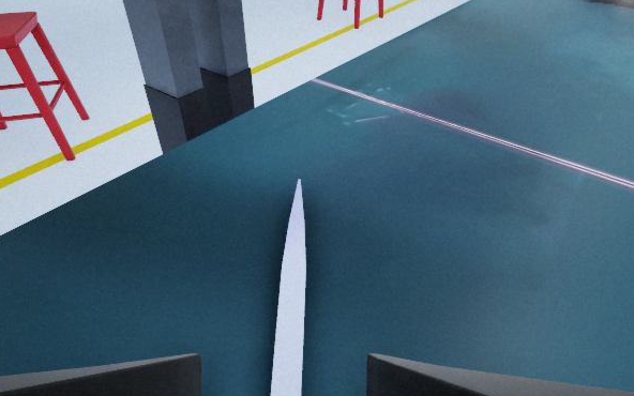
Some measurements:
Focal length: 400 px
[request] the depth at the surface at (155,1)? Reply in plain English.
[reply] From the lens, the surface at (155,1) is about 0.480 m away.
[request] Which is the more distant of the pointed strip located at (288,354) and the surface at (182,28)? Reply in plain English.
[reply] As for the pointed strip located at (288,354) and the surface at (182,28), the farther away is the surface at (182,28).
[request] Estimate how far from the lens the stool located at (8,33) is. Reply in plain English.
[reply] Seen from the camera, the stool located at (8,33) lies at a depth of 1.259 m.
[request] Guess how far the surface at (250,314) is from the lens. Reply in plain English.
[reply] The surface at (250,314) appears at a camera distance of 0.134 m.
